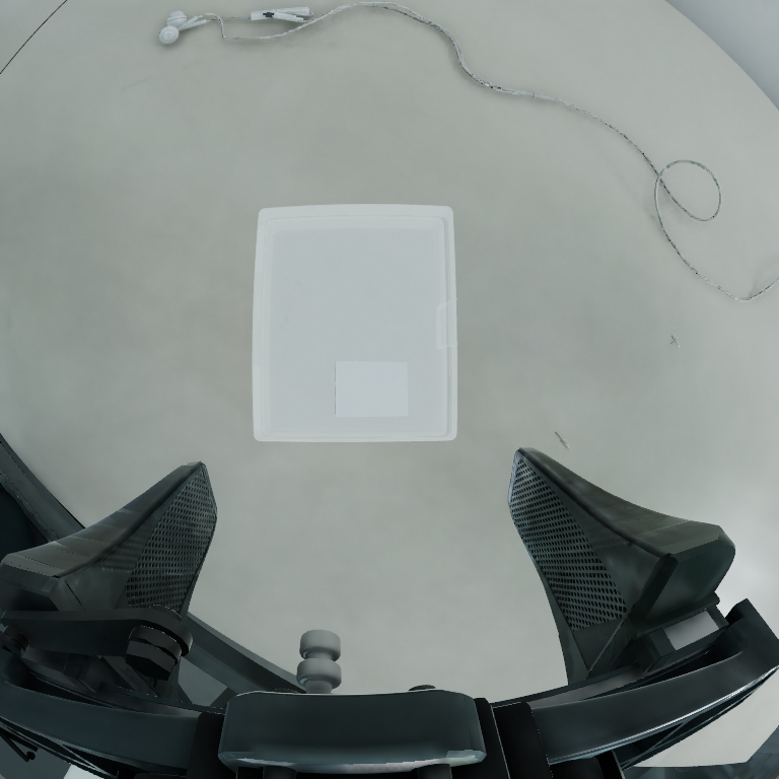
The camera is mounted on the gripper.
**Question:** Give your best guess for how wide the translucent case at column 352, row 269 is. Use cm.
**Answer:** 8.9 centimetres

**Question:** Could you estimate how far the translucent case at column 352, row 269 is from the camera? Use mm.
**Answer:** 167 millimetres

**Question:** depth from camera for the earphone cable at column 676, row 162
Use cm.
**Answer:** 16.6 centimetres

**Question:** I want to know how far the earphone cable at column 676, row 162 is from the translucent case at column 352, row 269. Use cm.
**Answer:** 20.3 centimetres

